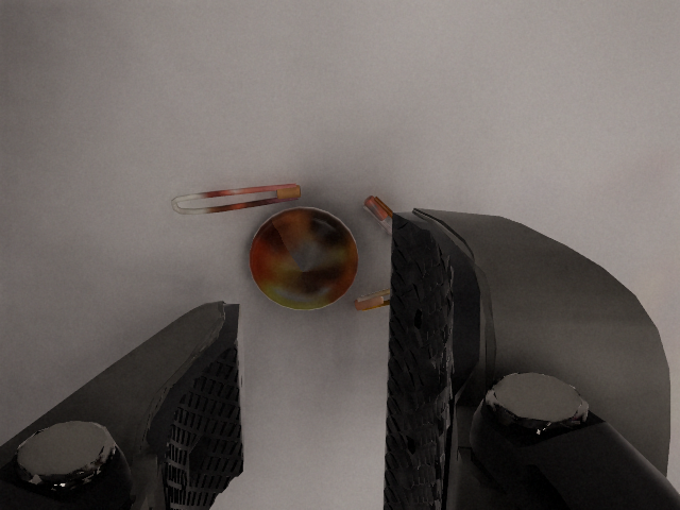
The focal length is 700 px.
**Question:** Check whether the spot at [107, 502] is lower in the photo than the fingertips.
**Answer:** yes

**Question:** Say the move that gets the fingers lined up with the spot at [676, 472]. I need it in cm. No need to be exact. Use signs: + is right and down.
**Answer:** (+8, +5)

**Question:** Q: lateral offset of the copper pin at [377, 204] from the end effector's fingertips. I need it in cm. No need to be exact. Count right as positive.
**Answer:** +1

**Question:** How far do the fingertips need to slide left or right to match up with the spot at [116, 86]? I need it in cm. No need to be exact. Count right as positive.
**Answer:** -3

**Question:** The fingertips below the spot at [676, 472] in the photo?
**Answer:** no

